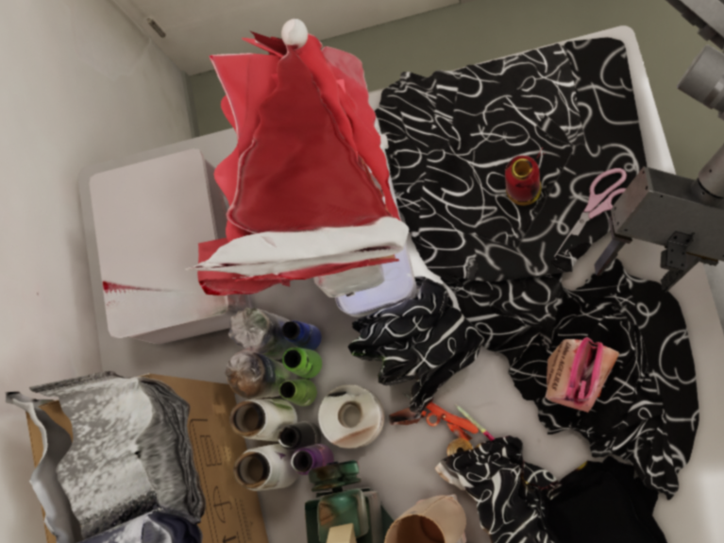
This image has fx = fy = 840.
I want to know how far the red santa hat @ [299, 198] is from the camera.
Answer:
Approximately 3.8 feet
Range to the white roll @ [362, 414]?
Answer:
Approximately 4.4 feet
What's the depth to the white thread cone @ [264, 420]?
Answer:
Approximately 4.1 feet
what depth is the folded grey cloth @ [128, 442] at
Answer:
Approximately 3.4 feet
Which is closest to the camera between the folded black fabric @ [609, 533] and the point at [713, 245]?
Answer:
The point at [713, 245]
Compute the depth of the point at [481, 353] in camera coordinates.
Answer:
Approximately 4.6 feet
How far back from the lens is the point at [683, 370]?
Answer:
Approximately 4.3 feet
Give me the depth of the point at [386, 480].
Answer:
Approximately 4.5 feet
